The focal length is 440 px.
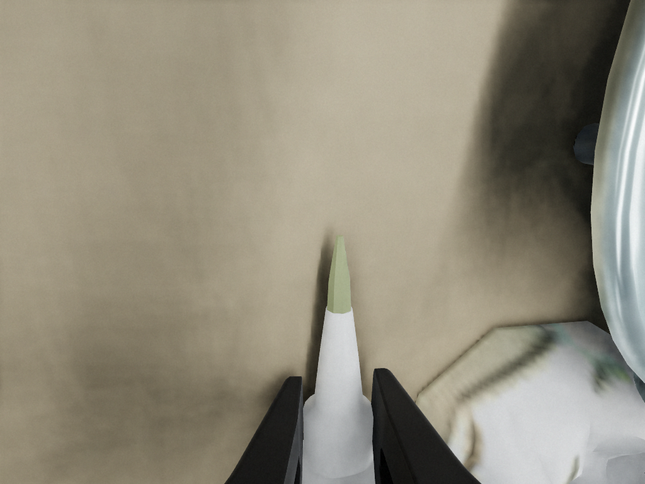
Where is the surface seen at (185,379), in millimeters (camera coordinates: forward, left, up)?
(92, 29, -29)

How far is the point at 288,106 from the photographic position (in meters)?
0.08

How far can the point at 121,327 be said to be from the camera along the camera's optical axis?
8.5 cm

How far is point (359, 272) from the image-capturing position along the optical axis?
0.10 metres

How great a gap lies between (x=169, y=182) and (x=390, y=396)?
55mm

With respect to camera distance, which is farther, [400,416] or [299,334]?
[299,334]

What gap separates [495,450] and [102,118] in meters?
0.11

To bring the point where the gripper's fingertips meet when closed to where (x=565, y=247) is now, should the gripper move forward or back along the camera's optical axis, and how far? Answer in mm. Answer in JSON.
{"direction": "forward", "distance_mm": 17}

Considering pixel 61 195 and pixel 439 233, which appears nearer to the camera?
pixel 61 195

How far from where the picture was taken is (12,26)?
6.6cm

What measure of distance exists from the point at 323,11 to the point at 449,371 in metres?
0.09

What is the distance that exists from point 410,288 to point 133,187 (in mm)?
63

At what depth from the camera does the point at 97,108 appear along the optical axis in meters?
0.07

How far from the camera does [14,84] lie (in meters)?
0.07

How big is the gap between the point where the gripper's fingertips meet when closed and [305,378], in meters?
0.009

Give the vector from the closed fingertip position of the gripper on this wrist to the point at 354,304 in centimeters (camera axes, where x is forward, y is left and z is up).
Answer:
(0.4, -0.4, 1.9)

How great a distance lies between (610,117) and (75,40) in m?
0.08

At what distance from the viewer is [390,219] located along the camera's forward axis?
0.312 feet

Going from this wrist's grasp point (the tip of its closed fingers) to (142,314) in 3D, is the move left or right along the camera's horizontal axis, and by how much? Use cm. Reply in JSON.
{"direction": "left", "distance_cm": 3.8}

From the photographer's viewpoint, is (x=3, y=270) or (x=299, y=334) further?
(x=299, y=334)

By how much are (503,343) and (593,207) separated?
5.2cm

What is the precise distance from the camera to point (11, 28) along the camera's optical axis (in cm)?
6.6

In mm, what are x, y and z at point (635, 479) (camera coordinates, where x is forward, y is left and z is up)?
(119, -84, -64)

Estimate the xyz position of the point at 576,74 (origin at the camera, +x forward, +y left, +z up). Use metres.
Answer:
(0.098, -0.056, 0.037)

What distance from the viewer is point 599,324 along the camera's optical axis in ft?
0.41
